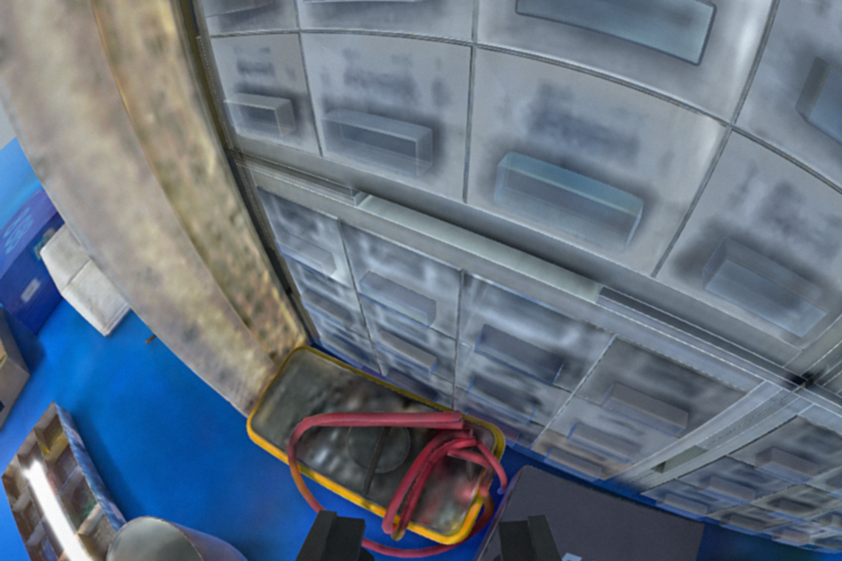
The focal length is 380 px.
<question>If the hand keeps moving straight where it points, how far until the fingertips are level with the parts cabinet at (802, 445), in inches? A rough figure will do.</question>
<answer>1 in</answer>
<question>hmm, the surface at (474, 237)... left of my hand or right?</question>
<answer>right</answer>
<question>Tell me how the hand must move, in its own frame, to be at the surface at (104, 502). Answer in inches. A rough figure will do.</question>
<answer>11 in to the left, 5 in down, 3 in forward</answer>
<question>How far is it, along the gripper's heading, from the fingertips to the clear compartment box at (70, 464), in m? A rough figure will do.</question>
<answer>0.07 m</answer>
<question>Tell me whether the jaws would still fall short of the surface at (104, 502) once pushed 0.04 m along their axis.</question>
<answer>yes</answer>
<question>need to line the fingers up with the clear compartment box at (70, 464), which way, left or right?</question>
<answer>left</answer>
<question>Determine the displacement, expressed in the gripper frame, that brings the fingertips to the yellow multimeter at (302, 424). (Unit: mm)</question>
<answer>93 mm to the left, 58 mm down, 127 mm forward</answer>
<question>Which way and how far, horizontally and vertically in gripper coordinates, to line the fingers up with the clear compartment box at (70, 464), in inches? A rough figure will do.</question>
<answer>13 in to the left, 5 in down</answer>
